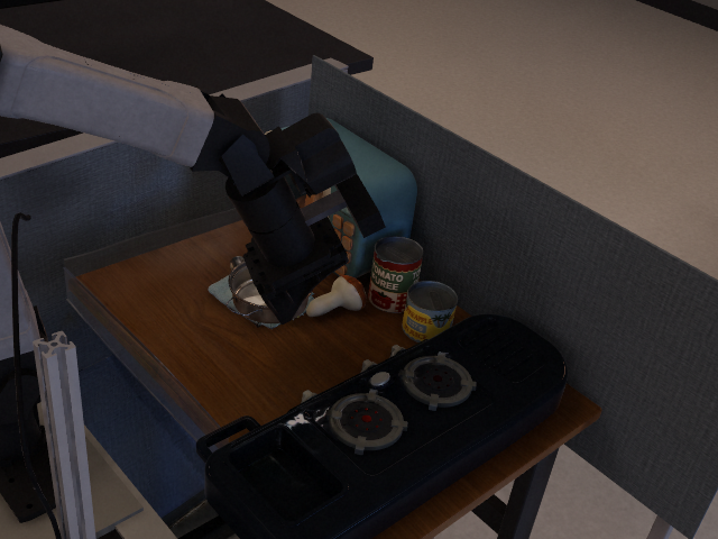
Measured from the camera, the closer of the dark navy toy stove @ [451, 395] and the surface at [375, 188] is the dark navy toy stove @ [451, 395].
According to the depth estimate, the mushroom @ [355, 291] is 114.4 cm from the camera.
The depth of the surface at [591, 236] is 100.4 cm.
